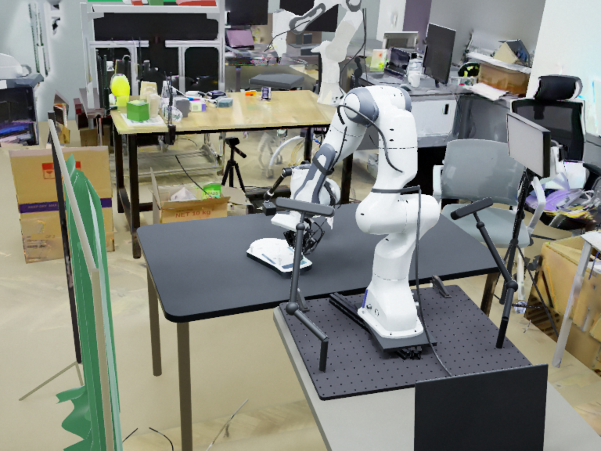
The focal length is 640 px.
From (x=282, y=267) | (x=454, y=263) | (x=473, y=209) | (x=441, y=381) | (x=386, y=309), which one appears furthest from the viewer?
(x=454, y=263)

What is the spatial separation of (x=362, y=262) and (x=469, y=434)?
3.234ft

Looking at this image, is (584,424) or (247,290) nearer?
(584,424)

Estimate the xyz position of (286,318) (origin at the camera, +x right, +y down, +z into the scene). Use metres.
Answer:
(-0.046, 0.292, 2.027)

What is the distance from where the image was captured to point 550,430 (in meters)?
1.65

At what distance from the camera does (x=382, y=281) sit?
6.334 feet

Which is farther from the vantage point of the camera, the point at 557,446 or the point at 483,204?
the point at 483,204

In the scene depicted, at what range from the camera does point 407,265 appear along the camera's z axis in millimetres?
1919

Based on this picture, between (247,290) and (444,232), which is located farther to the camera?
(444,232)

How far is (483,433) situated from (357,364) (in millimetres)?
437

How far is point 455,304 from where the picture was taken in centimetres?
215.4

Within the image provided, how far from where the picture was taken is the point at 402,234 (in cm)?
189.4

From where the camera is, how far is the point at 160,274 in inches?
87.92

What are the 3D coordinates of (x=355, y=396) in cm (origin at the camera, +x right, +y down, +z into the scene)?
(14.8, 46.0, 172.8)

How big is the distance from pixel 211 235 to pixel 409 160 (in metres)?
1.00

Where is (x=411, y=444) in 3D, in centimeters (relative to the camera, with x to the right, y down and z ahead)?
(27.2, 53.7, 157.9)

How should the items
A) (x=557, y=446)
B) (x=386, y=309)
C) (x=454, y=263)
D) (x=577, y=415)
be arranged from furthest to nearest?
(x=454, y=263), (x=386, y=309), (x=577, y=415), (x=557, y=446)

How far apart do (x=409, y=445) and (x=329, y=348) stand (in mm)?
406

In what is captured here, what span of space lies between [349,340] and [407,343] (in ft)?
0.58

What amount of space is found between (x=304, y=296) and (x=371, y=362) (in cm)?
39.5

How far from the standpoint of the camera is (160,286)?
7.095 feet

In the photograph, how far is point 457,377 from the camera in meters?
1.45

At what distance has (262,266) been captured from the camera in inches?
91.55
